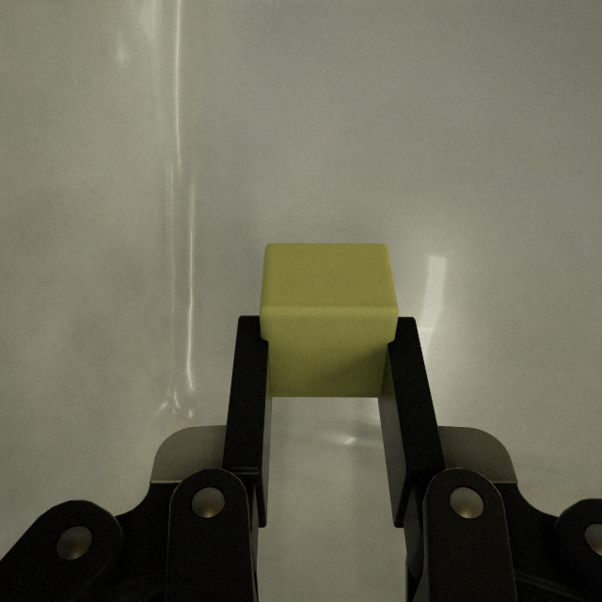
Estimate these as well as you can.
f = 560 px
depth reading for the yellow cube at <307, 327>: 11 cm
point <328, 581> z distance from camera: 17 cm
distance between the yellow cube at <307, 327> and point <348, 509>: 11 cm
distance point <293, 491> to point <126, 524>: 12 cm
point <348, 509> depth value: 20 cm
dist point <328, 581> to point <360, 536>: 2 cm
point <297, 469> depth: 21 cm
